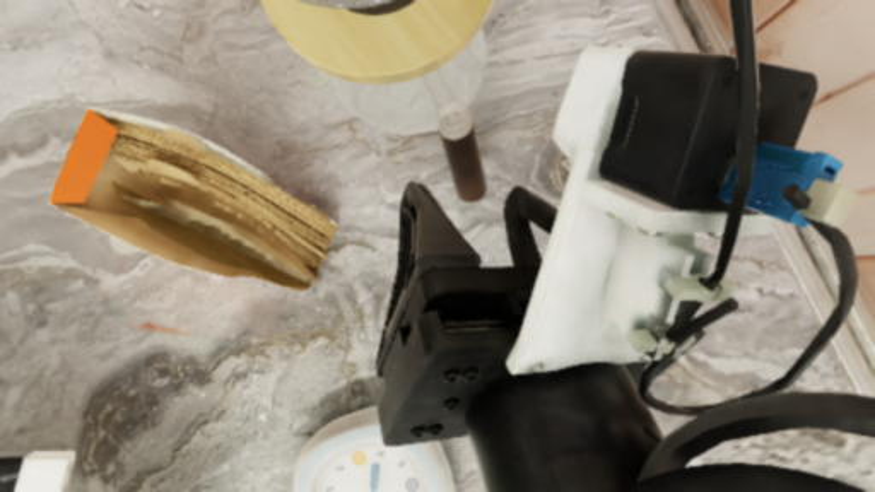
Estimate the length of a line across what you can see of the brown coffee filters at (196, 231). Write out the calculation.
Physical size ≈ 12.6 cm
Opposite edges: (116, 191), (307, 286)
Size in the image = √((307 - 116)² + (286 - 191)²) = 213 px
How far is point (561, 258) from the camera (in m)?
0.128
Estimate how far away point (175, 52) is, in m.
0.369
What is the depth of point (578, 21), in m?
0.354
